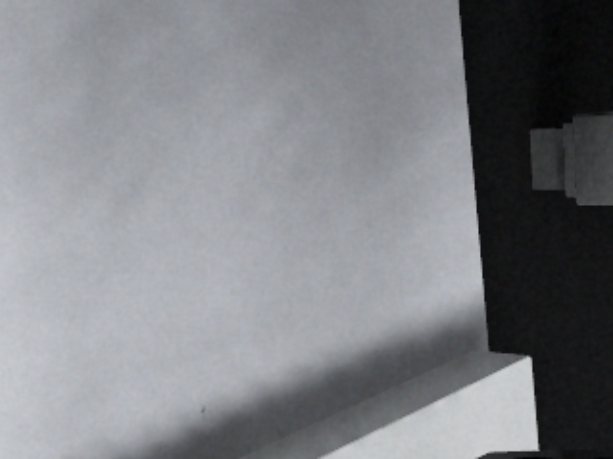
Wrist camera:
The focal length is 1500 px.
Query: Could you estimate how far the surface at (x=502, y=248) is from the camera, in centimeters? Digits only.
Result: 34.8
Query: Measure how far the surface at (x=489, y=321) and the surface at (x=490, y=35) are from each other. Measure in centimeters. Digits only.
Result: 6.4
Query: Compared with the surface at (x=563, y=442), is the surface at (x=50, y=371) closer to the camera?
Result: yes
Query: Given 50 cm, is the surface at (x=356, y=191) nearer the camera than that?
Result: yes
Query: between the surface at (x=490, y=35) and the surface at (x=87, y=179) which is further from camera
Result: surface at (x=490, y=35)
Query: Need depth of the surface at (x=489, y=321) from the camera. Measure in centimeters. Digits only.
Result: 34.4
